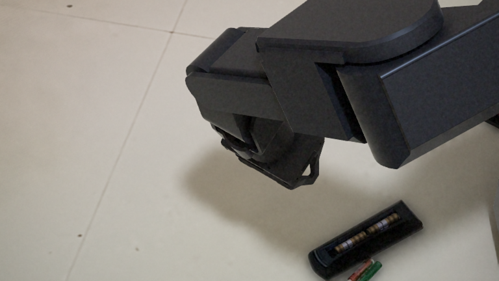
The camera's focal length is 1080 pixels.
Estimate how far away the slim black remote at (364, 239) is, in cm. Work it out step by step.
Physical span: about 16.2 cm
Edges: (312, 269), (413, 213)
Span in the image = sqrt((413 - 312)^2 + (269 - 213)^2) = 115 px
Distance = focal length * physical span / span in the image = 1080 * 16.2 / 115 = 152.1 cm
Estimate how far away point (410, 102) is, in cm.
78.9
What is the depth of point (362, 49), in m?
0.792
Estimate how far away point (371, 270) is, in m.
1.436
